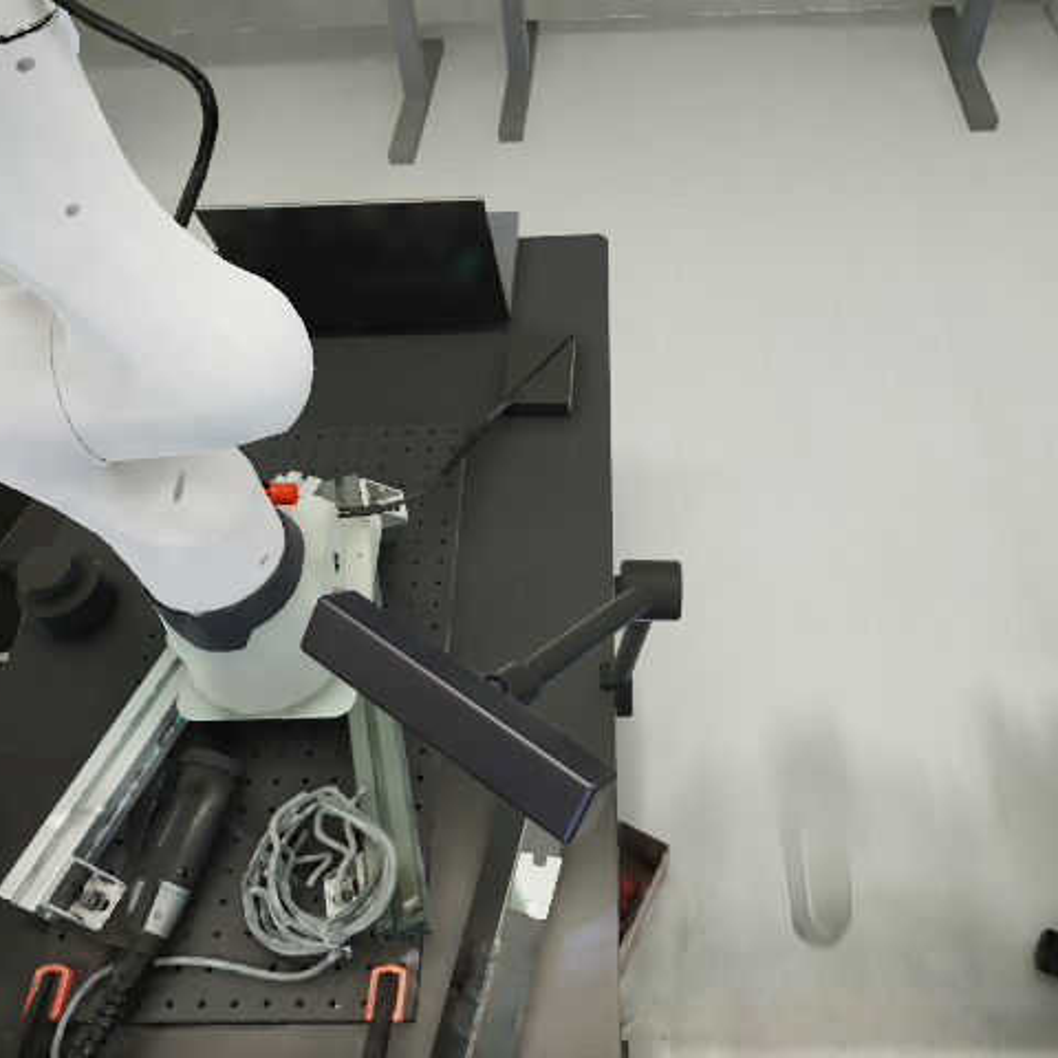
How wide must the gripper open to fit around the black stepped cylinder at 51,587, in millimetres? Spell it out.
ninety-seven millimetres

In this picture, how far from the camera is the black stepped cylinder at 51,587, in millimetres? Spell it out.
nine hundred five millimetres

